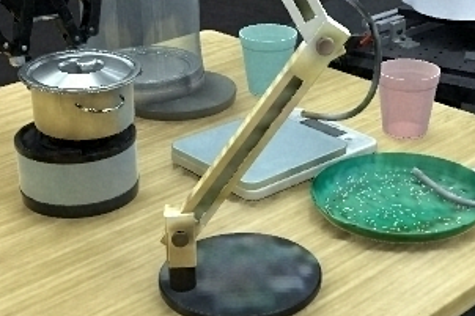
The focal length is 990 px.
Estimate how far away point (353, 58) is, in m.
1.562
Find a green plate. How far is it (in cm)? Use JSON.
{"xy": [384, 213], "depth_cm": 102.7}
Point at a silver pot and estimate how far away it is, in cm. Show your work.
Position in the image: (73, 112)
Edge pixels: (31, 104), (133, 102)
Span in the image = √((133 − 31)² + (104 − 102)²) = 102 px
True span ≈ 10.0 cm
Depth = focal length × true span / span in the image = 990 × 10.0 / 102 = 97.1 cm
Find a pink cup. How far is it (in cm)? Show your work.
Position in the image: (416, 104)
Edge pixels: (380, 99), (433, 99)
Span in the image = 433 − 380 = 53 px
True span ≈ 6.4 cm
Depth = focal length × true span / span in the image = 990 × 6.4 / 53 = 119.5 cm
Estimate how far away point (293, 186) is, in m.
1.084
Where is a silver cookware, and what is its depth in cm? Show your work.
Position in the image: (77, 65)
Edge pixels: (20, 70), (141, 70)
Span in the image = 141 − 20 = 121 px
True span ≈ 11.9 cm
Depth = focal length × true span / span in the image = 990 × 11.9 / 121 = 97.4 cm
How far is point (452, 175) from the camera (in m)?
1.100
